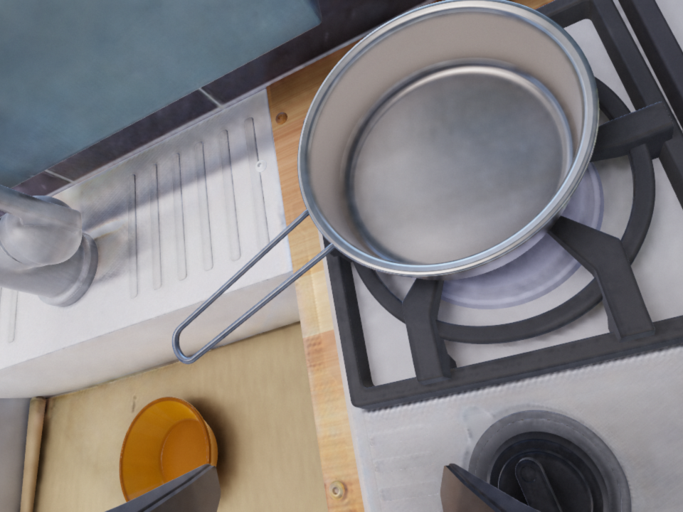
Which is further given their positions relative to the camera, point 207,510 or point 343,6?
point 343,6

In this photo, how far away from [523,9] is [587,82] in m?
0.03

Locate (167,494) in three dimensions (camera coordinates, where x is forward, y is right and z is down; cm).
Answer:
(9.0, -3.3, 4.5)

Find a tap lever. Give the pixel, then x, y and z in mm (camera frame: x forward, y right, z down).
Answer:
[45, 220], at (241, -149, -18)

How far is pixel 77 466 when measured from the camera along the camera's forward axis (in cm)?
39.2

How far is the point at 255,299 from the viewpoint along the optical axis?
0.880 feet

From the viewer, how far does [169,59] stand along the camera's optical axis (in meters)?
0.21

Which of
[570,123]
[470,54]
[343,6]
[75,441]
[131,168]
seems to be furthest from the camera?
[75,441]

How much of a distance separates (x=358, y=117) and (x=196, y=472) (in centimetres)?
14.4

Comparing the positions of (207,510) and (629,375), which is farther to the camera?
(629,375)

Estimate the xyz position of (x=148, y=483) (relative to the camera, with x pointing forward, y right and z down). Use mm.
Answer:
(337, -136, 161)

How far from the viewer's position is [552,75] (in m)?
0.16

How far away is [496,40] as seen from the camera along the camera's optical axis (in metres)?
0.17

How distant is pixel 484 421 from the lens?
168 mm

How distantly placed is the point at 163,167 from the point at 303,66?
0.349ft

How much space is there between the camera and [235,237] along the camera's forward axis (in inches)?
10.02

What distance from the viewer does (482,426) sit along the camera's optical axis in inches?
6.63

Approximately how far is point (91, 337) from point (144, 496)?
22.5cm
